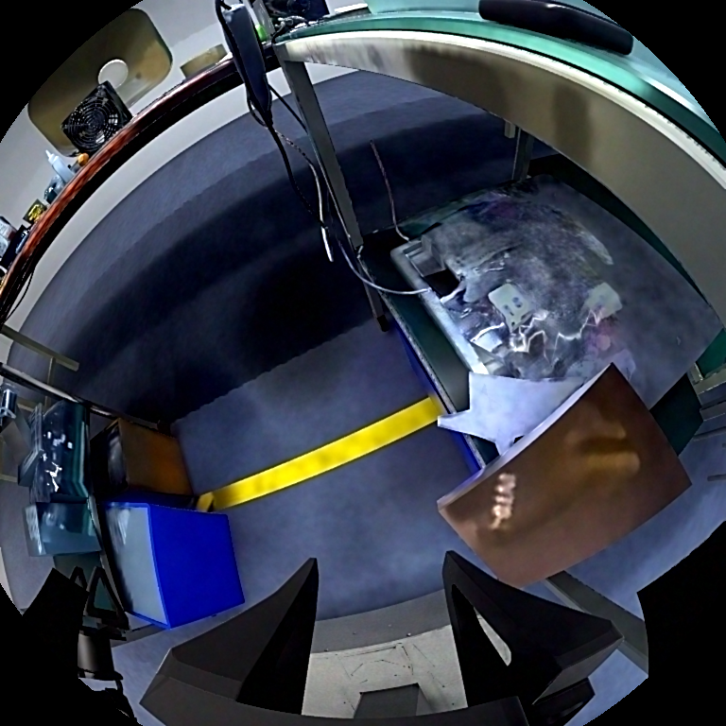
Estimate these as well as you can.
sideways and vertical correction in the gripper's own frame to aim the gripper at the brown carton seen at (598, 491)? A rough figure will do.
Right: 19 cm, down: 3 cm.
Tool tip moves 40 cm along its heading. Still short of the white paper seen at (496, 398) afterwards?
No.
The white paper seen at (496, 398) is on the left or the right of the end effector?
Right.
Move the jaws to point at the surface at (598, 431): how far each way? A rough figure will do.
Right: 19 cm, up: 1 cm.
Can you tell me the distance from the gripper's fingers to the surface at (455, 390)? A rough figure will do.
~32 cm.
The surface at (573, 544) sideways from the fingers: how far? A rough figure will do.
Right: 17 cm.
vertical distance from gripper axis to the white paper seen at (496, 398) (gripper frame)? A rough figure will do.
Up: 1 cm.
